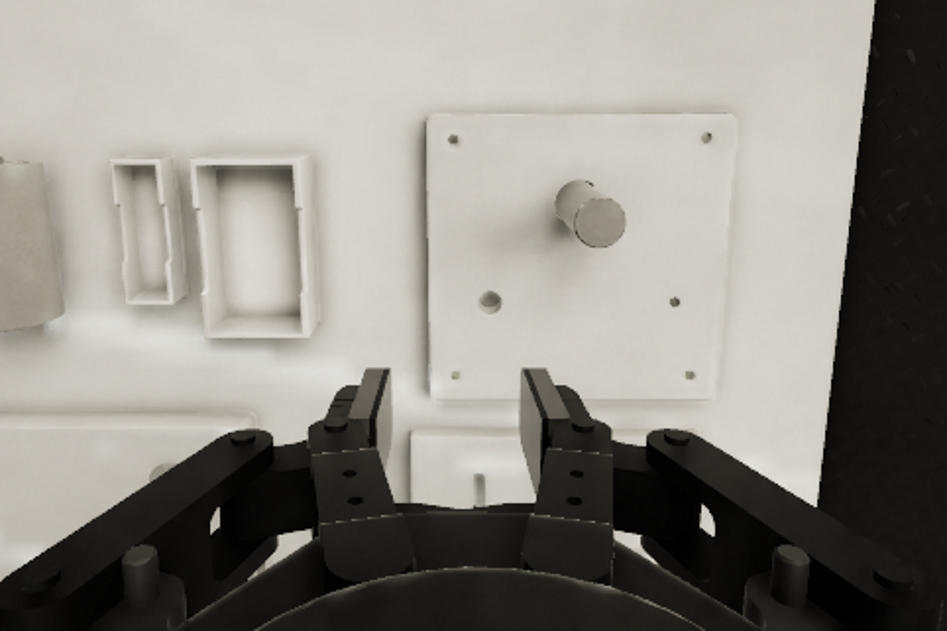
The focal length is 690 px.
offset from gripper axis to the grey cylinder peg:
Right: 4.1cm, up: 5.0cm
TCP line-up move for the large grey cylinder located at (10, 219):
Left: 15.3cm, up: 4.4cm
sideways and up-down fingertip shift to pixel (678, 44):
Right: 8.1cm, up: 10.5cm
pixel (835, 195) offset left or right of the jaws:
Right: 14.3cm
